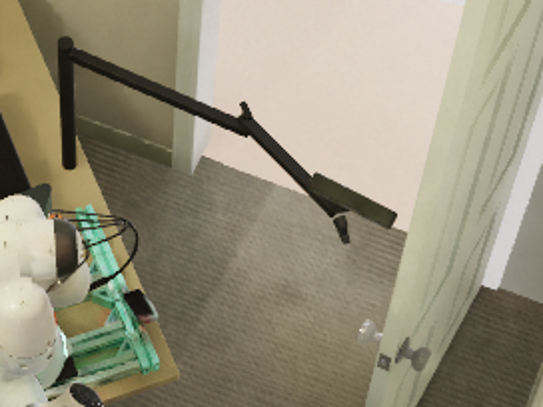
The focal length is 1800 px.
> What's the camera depth reading for pixel x=434, y=264? Tell me briefly.
The camera sees pixel x=434, y=264 at a depth of 3.61 metres.
> Of pixel x=40, y=330 and pixel x=250, y=310, which lies nearer to the camera? Use a full sentence.
Between pixel x=40, y=330 and pixel x=250, y=310, the one more in the foreground is pixel x=40, y=330.
> Estimate the camera's range to pixel x=536, y=228. Tell me briefly.
The camera depth at pixel x=536, y=228 is 4.51 metres.
> Which sits in front relative to the camera, pixel x=482, y=108 or pixel x=96, y=304? Use a full sentence.
Measured from the camera, the closer of pixel x=482, y=108 and pixel x=96, y=304 is pixel x=482, y=108.
> Camera distance of pixel x=428, y=170? Tell me briefly.
From the lens, pixel x=428, y=170 is about 3.13 metres away.
